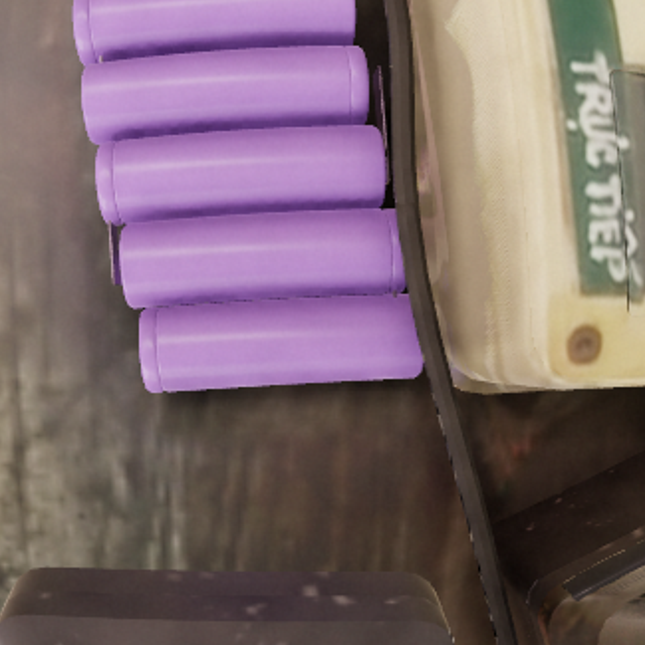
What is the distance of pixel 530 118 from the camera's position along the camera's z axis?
0.124m

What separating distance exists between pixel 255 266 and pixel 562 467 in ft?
0.323

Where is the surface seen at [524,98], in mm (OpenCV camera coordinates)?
(37, -41, 123)

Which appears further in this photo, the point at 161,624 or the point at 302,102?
the point at 302,102

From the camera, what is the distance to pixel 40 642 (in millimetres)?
86

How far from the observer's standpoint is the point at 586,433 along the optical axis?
185mm

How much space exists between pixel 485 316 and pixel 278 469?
0.069 metres

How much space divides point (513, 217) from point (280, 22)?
7.1 centimetres

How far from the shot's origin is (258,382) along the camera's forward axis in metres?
0.160

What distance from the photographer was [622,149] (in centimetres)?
12.4

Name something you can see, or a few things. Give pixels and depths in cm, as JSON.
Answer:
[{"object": "dark cable", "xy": [487, 578], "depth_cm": 15.4}]

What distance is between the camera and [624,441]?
0.186m

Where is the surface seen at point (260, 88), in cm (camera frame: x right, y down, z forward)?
(-1.2, -5.2, 15.3)

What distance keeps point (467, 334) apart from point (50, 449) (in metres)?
0.106

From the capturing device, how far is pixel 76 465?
172 millimetres

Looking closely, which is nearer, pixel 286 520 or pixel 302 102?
pixel 302 102

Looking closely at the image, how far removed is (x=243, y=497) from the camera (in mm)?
177
